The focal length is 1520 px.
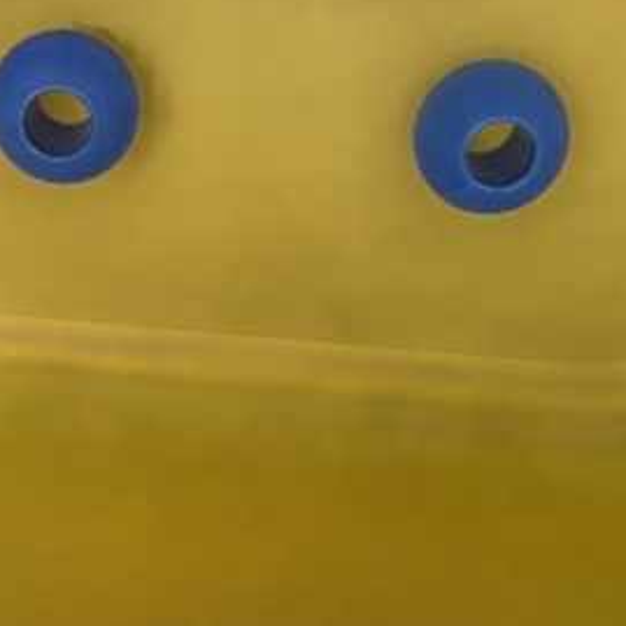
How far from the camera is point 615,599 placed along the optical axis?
183mm

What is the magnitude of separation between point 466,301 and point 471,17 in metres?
0.038

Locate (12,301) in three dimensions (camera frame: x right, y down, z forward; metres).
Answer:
(-0.041, -0.002, 0.205)

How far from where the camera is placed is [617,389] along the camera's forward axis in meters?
0.214

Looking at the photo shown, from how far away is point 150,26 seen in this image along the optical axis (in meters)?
0.192

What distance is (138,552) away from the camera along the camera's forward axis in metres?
0.178

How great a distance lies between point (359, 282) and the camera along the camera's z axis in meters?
0.207

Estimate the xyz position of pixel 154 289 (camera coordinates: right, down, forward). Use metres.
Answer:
(-0.021, -0.003, 0.205)

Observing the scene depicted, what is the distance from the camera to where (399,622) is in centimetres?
17.3

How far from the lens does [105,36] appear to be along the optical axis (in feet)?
0.629

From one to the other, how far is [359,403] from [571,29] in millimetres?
56

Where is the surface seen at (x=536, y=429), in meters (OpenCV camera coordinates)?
(0.030, 0.016, 0.212)

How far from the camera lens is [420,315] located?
0.209 m

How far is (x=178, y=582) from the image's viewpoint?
17.4 centimetres

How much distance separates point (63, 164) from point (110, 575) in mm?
49

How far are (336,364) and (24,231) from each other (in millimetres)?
46
